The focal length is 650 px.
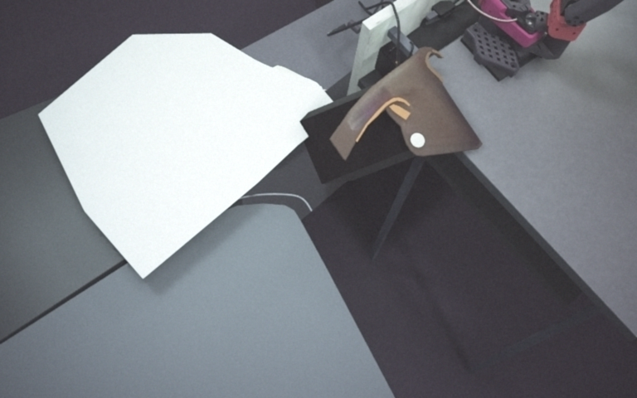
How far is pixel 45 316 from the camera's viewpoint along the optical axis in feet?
2.677

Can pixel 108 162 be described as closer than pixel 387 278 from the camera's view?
Yes

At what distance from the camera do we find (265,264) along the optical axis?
0.862m

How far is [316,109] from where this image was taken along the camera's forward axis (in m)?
0.897

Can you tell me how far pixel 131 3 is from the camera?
176.5 cm

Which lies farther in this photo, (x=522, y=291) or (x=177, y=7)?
(x=177, y=7)

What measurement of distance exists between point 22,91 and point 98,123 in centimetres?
89.9

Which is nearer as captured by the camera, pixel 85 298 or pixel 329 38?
pixel 85 298

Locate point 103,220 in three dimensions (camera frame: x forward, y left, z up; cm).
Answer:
(82.6, 27.2, -2.7)

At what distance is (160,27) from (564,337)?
1.273 meters

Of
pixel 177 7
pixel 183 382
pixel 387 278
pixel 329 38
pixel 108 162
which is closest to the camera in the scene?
pixel 183 382

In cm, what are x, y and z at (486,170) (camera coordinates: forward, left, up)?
(80.5, -20.7, 3.5)

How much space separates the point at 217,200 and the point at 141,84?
0.203 m

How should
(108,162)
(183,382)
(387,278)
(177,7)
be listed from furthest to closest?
(177,7) > (387,278) > (108,162) > (183,382)

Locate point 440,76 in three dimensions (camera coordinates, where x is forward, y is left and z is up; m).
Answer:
(0.818, -0.152, 0.153)

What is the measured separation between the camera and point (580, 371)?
1468mm

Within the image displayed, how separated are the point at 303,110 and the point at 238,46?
0.898 meters

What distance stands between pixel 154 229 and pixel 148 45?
28.0 cm

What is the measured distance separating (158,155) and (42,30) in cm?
106.5

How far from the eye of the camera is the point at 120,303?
82.9 cm

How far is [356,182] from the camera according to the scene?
1609 mm

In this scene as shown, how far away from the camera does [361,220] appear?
1.570m

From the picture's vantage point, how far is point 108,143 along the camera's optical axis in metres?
0.865
